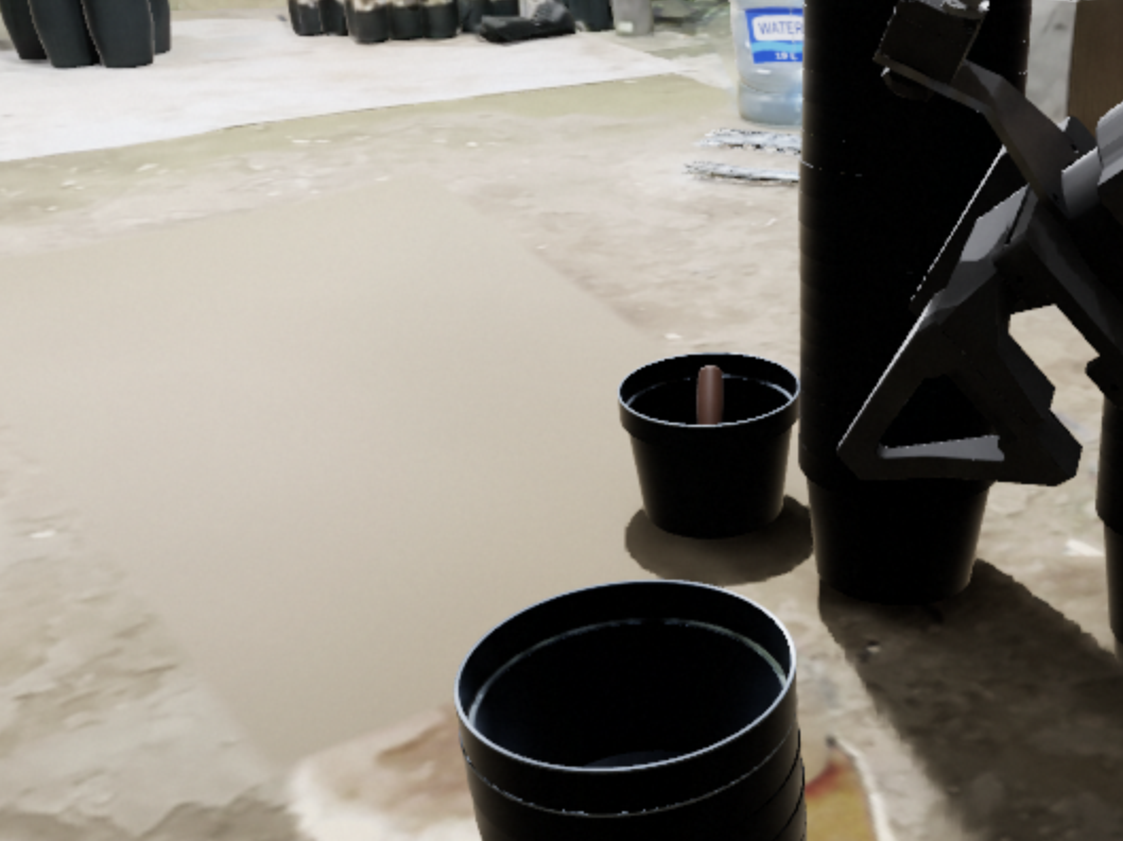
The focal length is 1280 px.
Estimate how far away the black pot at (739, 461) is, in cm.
98.8
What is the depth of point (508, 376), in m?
1.294
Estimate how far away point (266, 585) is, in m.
0.948
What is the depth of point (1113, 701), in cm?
79.4
